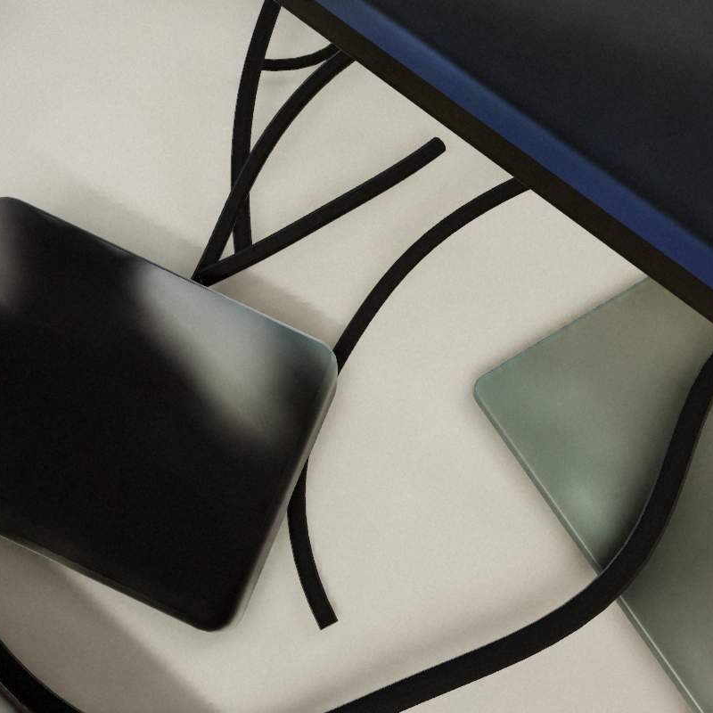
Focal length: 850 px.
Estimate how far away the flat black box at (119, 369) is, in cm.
22.8
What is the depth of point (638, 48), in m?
0.12
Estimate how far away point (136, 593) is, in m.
0.21
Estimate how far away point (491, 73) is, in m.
0.14
